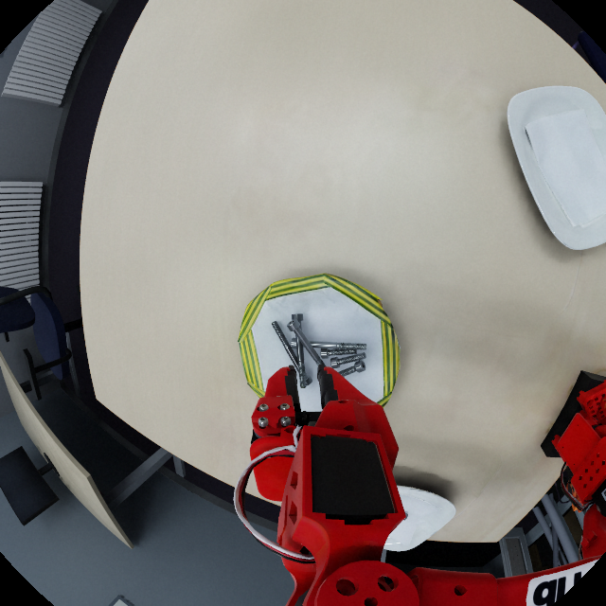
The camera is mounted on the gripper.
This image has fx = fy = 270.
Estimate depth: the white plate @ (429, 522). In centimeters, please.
23.6 centimeters.
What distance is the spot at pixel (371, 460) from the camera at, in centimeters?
7.7 centimeters.
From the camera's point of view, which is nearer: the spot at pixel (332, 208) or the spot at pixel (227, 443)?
The spot at pixel (332, 208).
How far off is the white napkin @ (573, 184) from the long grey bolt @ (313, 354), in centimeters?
29.1 centimeters.
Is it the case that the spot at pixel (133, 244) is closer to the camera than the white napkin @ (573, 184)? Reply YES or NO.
NO.
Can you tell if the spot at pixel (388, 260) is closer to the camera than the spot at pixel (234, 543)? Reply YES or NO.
YES.
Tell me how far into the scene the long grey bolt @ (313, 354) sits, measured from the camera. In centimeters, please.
22.9 centimeters.
